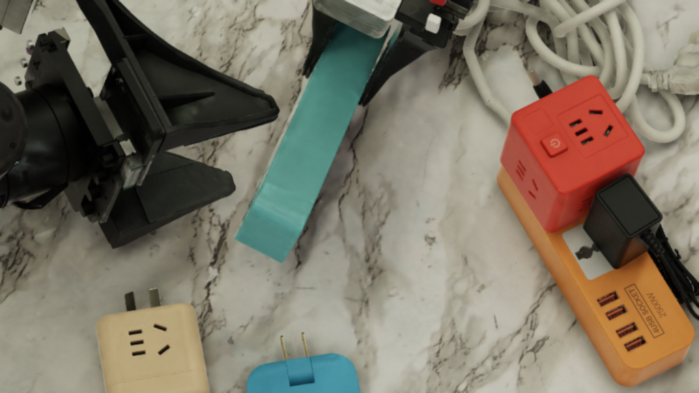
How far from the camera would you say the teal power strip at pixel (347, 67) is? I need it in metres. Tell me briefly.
Around 1.27 m.
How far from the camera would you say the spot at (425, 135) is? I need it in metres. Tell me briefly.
Around 1.36 m.
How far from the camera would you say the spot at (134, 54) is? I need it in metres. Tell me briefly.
Around 1.20 m.
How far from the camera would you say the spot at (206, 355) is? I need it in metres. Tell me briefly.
Around 1.30 m.
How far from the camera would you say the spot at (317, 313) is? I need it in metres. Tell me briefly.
Around 1.31 m.
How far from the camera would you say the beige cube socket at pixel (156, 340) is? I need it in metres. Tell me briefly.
Around 1.24 m.
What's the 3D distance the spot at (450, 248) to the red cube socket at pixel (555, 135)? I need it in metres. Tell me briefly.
It's about 0.11 m.
